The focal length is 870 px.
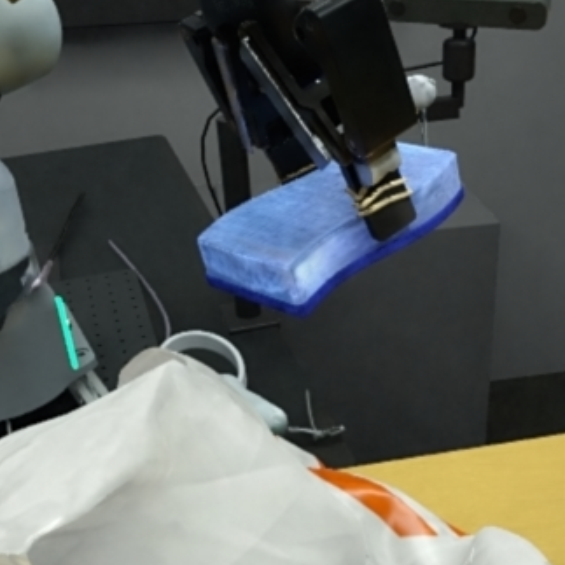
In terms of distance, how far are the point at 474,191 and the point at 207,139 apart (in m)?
0.723

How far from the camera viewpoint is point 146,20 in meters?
1.959

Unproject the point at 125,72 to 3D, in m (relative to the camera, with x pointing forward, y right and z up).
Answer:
(2.060, -0.363, 0.486)

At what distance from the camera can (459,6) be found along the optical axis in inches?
33.38

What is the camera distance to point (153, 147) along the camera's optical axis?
169.7 cm

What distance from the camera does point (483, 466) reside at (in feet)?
2.228

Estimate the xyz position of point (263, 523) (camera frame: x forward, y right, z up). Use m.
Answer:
(0.306, -0.007, -0.085)

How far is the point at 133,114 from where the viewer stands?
2105 millimetres

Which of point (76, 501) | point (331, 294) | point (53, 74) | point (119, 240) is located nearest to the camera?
point (76, 501)

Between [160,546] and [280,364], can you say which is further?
[280,364]

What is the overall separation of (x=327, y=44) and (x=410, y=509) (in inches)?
7.55

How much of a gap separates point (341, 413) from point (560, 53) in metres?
1.059

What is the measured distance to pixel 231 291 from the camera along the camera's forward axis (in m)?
0.379

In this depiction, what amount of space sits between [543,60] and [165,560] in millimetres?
2125

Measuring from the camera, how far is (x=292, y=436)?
0.865m

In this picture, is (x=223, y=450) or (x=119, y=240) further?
(x=119, y=240)

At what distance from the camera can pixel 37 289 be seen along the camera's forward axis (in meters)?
0.849
